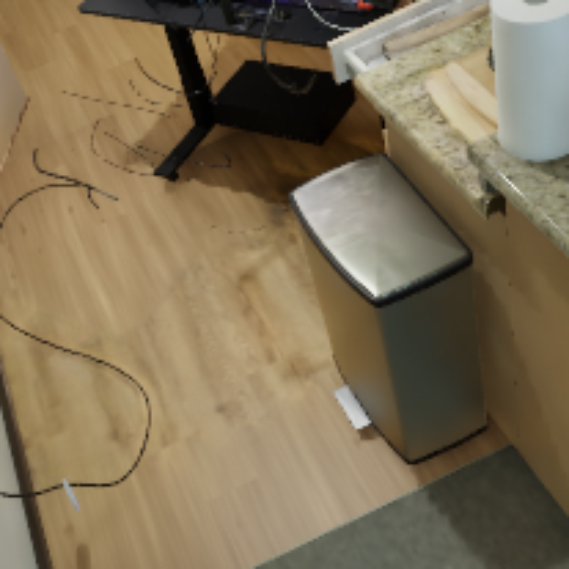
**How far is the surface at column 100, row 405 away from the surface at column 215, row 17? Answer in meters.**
1.18m

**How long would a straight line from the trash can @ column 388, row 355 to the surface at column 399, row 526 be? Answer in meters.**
0.48m

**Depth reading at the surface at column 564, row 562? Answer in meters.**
2.13m

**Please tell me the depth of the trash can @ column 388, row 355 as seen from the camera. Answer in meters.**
2.03m

